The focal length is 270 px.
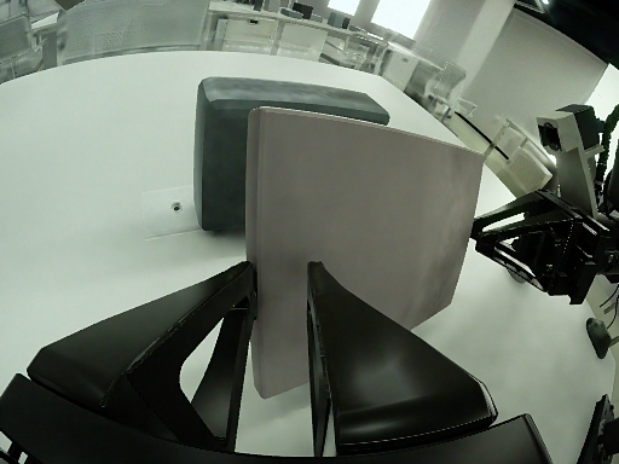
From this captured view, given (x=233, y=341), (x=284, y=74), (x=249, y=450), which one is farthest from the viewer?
(x=284, y=74)

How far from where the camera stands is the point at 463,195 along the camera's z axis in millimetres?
161

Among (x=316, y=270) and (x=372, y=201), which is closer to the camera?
(x=316, y=270)

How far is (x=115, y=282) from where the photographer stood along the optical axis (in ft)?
0.576

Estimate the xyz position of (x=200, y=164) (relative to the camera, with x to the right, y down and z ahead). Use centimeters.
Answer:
(-7.8, -4.8, 17.8)

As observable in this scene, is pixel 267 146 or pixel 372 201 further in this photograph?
pixel 372 201

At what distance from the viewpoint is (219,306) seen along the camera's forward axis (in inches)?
2.38

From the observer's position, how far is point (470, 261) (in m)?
0.325

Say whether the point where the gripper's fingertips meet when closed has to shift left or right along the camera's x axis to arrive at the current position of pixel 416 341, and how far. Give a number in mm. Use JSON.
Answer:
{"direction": "right", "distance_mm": 26}

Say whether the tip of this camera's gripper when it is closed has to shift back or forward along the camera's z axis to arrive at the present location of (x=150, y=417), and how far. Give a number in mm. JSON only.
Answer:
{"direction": "back", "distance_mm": 69}

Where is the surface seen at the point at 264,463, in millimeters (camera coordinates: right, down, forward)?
(-4, 19, 16)

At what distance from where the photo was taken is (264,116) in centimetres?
7.7

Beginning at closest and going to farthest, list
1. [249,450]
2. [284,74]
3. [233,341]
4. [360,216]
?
[233,341]
[360,216]
[249,450]
[284,74]

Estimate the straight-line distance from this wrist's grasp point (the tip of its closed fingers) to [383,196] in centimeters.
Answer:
5.7

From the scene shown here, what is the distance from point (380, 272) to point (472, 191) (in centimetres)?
10.2

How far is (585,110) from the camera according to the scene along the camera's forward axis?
0.340 feet

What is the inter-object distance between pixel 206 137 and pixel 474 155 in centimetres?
18.1

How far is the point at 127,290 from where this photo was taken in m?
0.176

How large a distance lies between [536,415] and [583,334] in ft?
0.997

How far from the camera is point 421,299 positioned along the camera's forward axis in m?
0.168

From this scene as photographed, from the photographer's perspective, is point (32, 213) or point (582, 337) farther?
point (582, 337)

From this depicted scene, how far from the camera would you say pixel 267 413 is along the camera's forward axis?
0.154 metres

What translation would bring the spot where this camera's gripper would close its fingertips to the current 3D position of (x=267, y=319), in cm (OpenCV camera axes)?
(-0.6, 1.8, 0.4)

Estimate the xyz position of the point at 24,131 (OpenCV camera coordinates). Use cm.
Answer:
(-45.1, -16.0, 23.2)

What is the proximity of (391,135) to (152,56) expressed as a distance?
712 millimetres

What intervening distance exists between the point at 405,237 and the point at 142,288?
0.193 m

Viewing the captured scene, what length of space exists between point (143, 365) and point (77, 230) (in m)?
0.252
